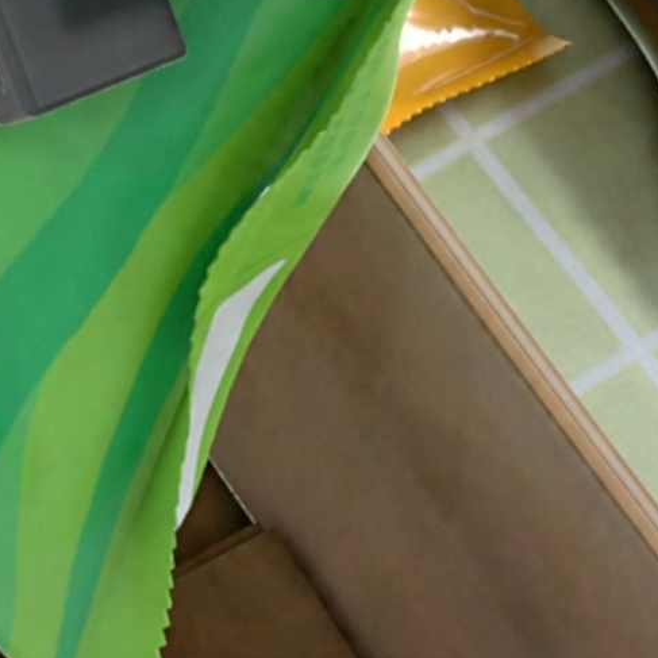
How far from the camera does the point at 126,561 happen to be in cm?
67.7

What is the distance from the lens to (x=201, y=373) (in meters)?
0.673

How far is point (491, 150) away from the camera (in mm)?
930

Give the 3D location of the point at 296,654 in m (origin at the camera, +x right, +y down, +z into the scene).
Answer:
(-0.005, 0.052, 0.871)

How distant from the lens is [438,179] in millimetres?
927

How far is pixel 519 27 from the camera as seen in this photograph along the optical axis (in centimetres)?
94.0

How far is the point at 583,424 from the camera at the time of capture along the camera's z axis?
0.738 m

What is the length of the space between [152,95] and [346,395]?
0.649 ft

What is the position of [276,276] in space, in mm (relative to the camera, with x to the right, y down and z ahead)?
(-7, -7, 676)

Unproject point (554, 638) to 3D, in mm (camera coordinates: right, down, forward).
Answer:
(33, 45, 796)

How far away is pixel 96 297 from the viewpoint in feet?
2.139

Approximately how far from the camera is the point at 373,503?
841 millimetres

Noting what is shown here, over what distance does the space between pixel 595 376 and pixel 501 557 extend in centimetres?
11.4

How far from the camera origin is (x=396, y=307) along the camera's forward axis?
78.4 centimetres

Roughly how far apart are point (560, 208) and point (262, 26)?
0.990ft

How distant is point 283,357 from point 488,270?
0.276 feet
